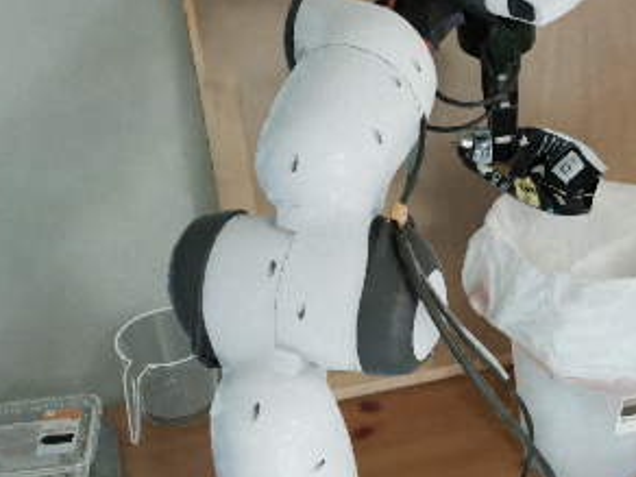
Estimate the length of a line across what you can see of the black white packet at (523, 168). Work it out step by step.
Actual span ≈ 7.9 cm
Opposite edges: (512, 198), (540, 126)
Apparent span = sqrt((540 - 512)^2 + (198 - 126)^2) = 77 px
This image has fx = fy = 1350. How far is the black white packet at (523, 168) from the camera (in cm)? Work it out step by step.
Distance from the camera = focal length * actual span / apparent span = 1350 * 7.9 / 77 = 138.5 cm
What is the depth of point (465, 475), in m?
1.681
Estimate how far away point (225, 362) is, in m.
1.024
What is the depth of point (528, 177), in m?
1.440
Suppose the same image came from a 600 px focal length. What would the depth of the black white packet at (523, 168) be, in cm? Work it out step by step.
Distance from the camera = focal length * actual span / apparent span = 600 * 7.9 / 77 = 61.6 cm
